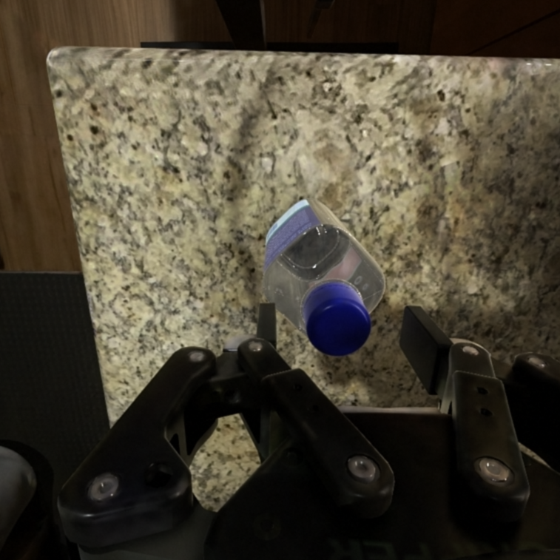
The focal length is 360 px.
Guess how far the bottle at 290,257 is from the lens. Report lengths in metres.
roughly 0.202 metres
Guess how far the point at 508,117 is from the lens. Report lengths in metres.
roughly 0.301 metres
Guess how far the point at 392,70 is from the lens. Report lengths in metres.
roughly 0.288 metres
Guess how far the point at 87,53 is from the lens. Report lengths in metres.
roughly 0.282 metres
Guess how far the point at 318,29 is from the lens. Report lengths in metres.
roughly 1.060 metres
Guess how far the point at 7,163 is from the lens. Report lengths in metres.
roughly 1.175 metres
